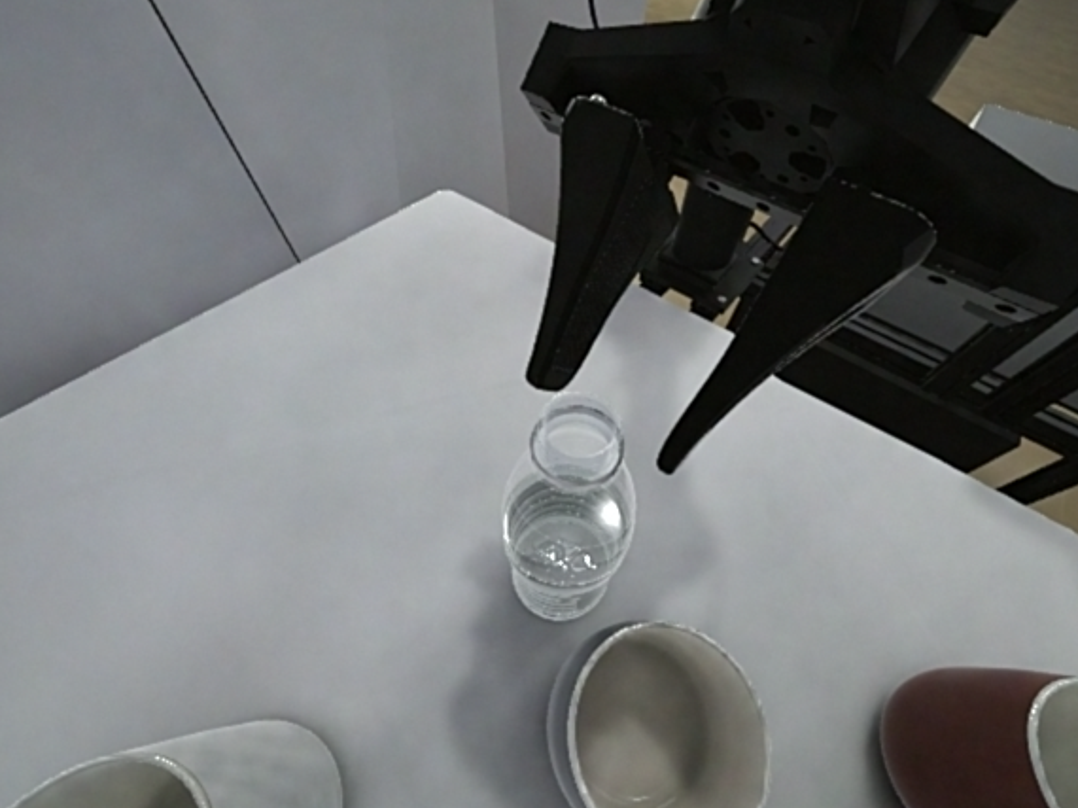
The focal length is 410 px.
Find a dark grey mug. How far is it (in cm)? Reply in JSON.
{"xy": [642, 740], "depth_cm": 22.4}
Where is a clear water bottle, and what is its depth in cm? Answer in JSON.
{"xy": [570, 466], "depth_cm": 11.9}
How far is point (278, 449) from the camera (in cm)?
30.7
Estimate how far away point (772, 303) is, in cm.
9.4
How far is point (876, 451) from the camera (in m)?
0.341
